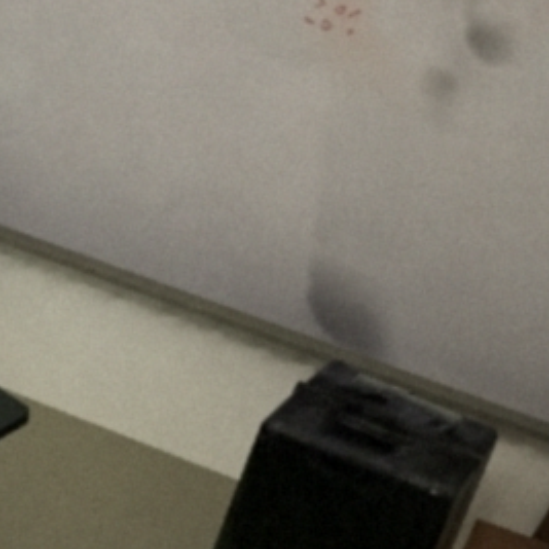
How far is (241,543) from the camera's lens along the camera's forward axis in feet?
10.719

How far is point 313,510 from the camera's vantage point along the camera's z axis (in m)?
3.161

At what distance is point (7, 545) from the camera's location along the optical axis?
360.6 centimetres

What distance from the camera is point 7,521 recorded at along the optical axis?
12.075 ft

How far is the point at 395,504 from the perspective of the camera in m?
3.086
